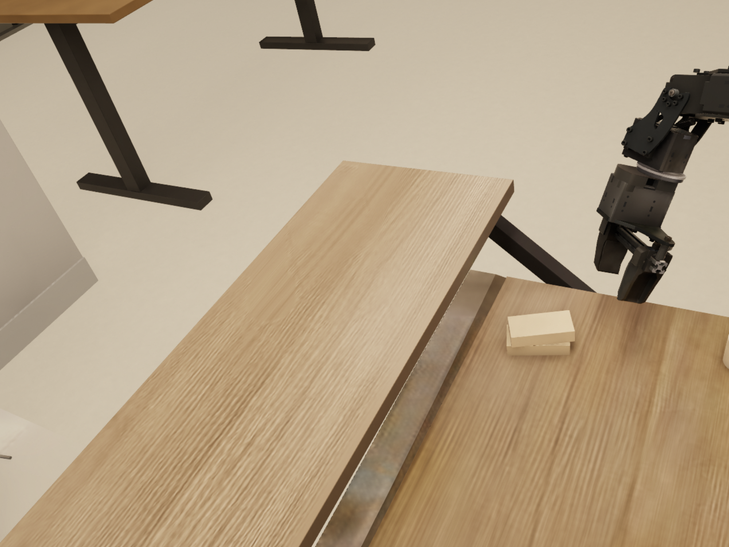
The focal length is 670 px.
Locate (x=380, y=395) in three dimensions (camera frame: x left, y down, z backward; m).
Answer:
(-0.012, 0.090, -0.494)

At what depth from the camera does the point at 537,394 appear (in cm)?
63.0

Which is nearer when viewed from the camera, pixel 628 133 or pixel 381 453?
pixel 628 133

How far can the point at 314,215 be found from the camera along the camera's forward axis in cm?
68.9

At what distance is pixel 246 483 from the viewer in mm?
459

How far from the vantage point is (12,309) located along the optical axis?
1944mm

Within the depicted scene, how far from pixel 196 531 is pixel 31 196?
69.42 inches

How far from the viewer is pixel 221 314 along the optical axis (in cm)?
59.9

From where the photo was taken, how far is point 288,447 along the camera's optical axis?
1.556 ft

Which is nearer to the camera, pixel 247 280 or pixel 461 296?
pixel 247 280

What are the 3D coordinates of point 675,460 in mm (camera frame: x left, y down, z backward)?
(-257, 154, -554)

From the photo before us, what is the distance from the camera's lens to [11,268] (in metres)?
1.919

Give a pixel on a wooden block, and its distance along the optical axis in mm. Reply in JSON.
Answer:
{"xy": [543, 348], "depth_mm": 657}

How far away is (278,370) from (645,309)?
0.387 metres

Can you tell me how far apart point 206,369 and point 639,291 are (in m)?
0.370

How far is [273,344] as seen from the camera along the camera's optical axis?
55.7cm

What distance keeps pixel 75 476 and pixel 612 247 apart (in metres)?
0.485

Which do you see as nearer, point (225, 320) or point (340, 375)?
point (340, 375)
